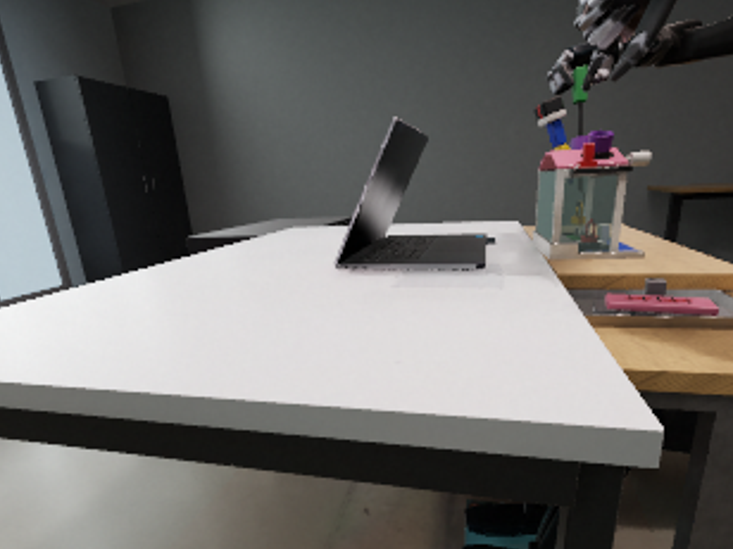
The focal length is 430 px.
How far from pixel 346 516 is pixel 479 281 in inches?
34.18

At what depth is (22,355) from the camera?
429 mm

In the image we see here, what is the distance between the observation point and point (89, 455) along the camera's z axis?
1.51 m

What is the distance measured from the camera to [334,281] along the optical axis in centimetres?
67.3

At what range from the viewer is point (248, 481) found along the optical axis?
4.287 ft

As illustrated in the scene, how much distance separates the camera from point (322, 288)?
0.63 m

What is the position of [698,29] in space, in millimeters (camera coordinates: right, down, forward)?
(726, -523, 979)

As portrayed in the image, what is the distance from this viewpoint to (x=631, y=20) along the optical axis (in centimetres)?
56.4

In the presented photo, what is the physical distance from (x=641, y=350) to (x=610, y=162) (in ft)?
1.25

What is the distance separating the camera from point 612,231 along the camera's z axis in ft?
2.32

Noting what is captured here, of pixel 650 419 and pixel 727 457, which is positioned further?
pixel 727 457

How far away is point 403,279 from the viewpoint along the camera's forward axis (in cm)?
66.0

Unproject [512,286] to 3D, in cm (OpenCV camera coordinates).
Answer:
(20.0, 2.1, 57.8)

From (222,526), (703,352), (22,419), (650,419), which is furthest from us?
(222,526)

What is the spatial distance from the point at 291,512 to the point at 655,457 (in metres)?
1.15

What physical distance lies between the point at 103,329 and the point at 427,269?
18.36 inches

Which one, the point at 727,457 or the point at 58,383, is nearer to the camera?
the point at 58,383
